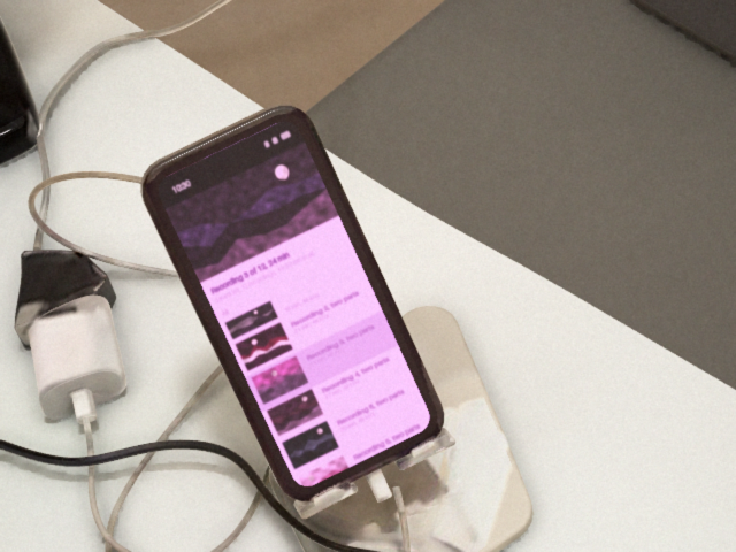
<question>Figure out whether the phone at pixel (299,362) or the surface at (430,124) is nearer the camera.</question>
<answer>the phone at pixel (299,362)</answer>
<question>Figure out whether the surface at (209,288) or the surface at (399,108) is nearer the camera.</question>
<answer>the surface at (209,288)</answer>
<question>Figure out whether the surface at (719,377) or the white charger at pixel (78,369) is nearer the camera.</question>
<answer>the white charger at pixel (78,369)</answer>
<question>Measure how far the surface at (399,108) and the white charger at pixel (78,369) are from each other. Round it.</question>
<answer>0.6 meters</answer>
<question>Is the gap between the camera and the surface at (559,385) smaller than 0.8 meters? Write 1 for yes and 0 for no.</question>
<answer>0</answer>
